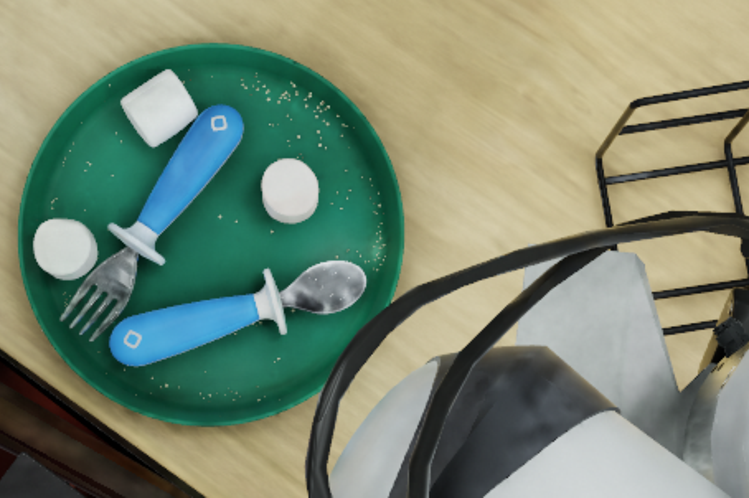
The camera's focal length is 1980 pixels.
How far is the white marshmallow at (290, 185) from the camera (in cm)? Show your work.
Actual span: about 3.1 cm
Opposite edges: (290, 158), (290, 222)
Span in pixels = 222 - 158 = 64 px
Depth = focal length * actual span / span in pixels = 1980 * 3.1 / 64 = 95.9 cm
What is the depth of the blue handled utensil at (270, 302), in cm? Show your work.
Actual span: about 12.5 cm
Opposite edges: (110, 338), (365, 281)
Span in pixels = sqrt((365 - 110)^2 + (338 - 281)^2) = 261 px
Depth = focal length * actual span / span in pixels = 1980 * 12.5 / 261 = 94.8 cm
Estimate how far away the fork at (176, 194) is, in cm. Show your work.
Actual span: about 13.0 cm
Opposite edges: (69, 326), (240, 117)
Span in pixels = sqrt((240 - 69)^2 + (326 - 117)^2) = 270 px
Depth = focal length * actual span / span in pixels = 1980 * 13.0 / 270 = 95.3 cm
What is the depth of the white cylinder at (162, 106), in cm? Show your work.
Actual span: about 3.1 cm
Opposite edges: (133, 126), (186, 91)
Span in pixels = sqrt((186 - 133)^2 + (126 - 91)^2) = 64 px
Depth = focal length * actual span / span in pixels = 1980 * 3.1 / 64 = 95.9 cm
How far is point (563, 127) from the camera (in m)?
0.995
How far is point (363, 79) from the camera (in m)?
0.995
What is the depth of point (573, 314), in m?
0.661
